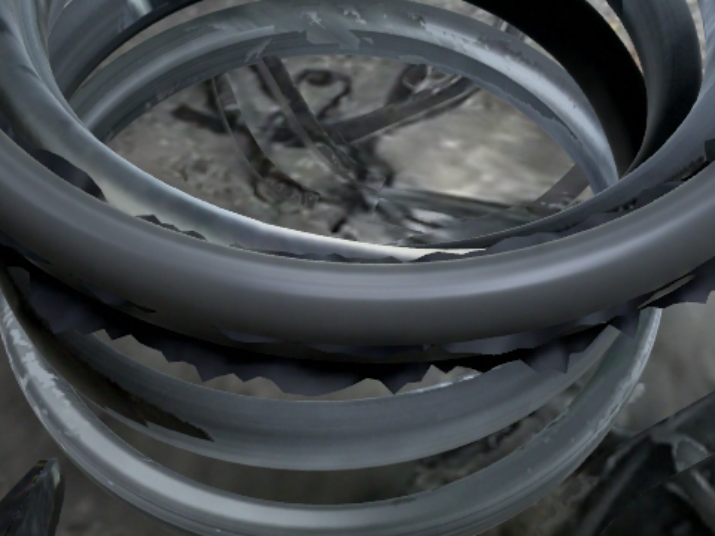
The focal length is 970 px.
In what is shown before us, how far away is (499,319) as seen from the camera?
0.187 m

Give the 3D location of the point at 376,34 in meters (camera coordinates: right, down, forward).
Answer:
(0.009, -0.110, 0.460)

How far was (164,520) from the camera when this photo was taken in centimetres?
32.5

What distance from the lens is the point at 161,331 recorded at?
20.1 cm

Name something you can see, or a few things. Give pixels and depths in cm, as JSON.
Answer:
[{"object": "dark grey ring", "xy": [551, 289], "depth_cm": 18.7}]

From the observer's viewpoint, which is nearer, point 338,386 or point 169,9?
point 338,386

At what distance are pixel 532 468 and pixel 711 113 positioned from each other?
126mm

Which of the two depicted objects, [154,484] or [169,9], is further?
[169,9]

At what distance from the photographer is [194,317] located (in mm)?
190

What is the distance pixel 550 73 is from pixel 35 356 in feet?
0.803

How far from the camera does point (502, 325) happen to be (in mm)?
188

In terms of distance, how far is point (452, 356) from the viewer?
19.6 cm

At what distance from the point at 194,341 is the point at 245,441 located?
11.0 cm

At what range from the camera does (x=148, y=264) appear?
0.610ft

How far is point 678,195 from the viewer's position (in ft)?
0.650

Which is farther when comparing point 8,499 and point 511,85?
point 511,85

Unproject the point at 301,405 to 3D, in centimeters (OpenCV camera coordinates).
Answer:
(-1.7, 4.3, 30.1)

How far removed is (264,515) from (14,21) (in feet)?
0.553
